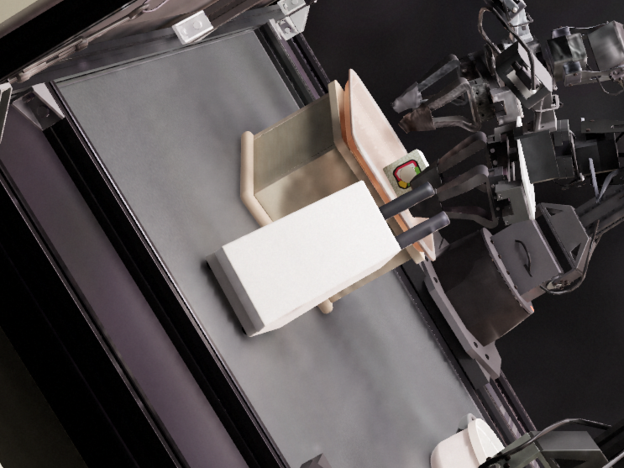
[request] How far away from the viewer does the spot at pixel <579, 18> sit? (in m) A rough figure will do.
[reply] 2.1
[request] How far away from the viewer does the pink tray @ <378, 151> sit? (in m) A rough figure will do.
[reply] 1.6
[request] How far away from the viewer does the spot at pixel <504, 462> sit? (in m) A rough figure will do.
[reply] 1.0
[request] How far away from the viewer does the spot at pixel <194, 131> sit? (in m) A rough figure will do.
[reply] 1.4
